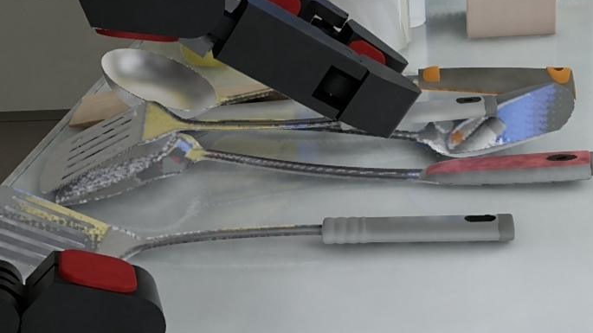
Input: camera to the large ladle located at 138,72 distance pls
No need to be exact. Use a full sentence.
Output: The large ladle located at 138,72 lies at roughly 82 cm from the camera.
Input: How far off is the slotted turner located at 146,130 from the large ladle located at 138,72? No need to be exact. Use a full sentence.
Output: The real-world distance between the large ladle located at 138,72 and the slotted turner located at 146,130 is approximately 14 cm.
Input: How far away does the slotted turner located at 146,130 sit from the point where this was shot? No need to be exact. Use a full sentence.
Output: Along the camera's viewing axis, the slotted turner located at 146,130 is 70 cm out.
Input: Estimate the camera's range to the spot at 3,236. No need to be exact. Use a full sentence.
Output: Measured from the camera, the spot at 3,236 is 60 cm away.
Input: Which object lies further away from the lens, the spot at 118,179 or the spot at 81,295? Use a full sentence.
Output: Of the pair the spot at 118,179 and the spot at 81,295, the one farther out is the spot at 118,179.
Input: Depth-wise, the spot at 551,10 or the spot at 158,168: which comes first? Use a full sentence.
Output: For the spot at 551,10 versus the spot at 158,168, closer to the camera is the spot at 158,168.
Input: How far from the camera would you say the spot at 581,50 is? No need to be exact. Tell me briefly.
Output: The depth of the spot at 581,50 is 86 cm.
